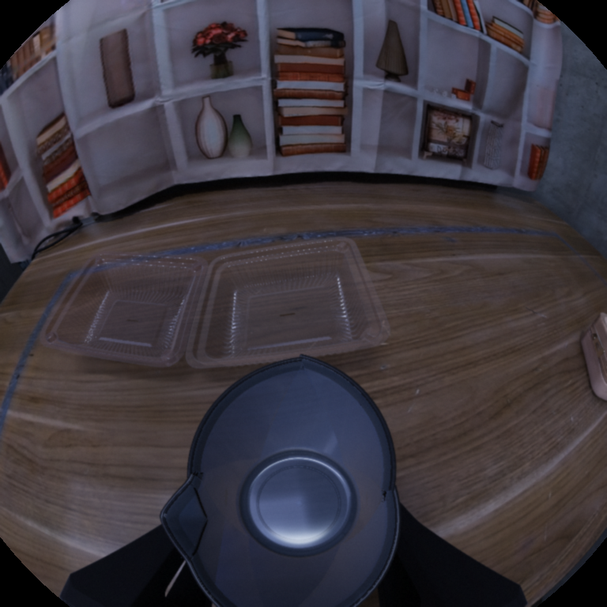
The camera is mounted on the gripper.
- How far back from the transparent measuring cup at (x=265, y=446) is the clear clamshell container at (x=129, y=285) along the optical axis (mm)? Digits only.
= 131
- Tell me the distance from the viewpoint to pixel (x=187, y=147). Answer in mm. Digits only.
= 415
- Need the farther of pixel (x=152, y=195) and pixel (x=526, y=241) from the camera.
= pixel (x=152, y=195)
